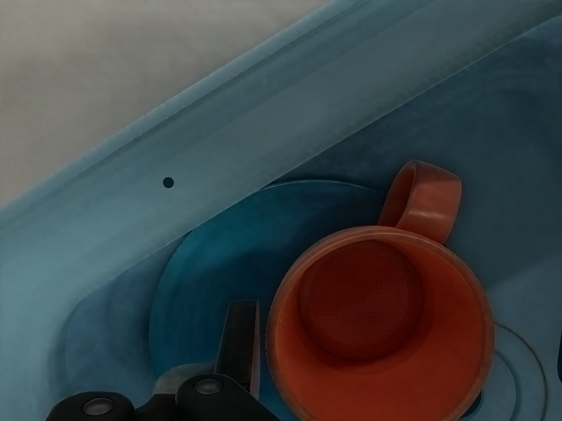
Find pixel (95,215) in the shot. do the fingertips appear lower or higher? Lower.
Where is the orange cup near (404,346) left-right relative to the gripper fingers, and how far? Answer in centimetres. 0.7 centimeters right.
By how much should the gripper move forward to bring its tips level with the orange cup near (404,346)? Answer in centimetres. 2.8 centimeters.
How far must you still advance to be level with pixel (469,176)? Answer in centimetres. 4.2 centimeters.
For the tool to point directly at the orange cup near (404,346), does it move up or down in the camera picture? Down.
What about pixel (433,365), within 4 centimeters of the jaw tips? Yep.
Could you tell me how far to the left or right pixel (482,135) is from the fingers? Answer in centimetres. 3.0 centimeters right.
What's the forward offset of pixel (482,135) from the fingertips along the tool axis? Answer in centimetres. 4.3 centimeters.
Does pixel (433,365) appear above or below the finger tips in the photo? Below.
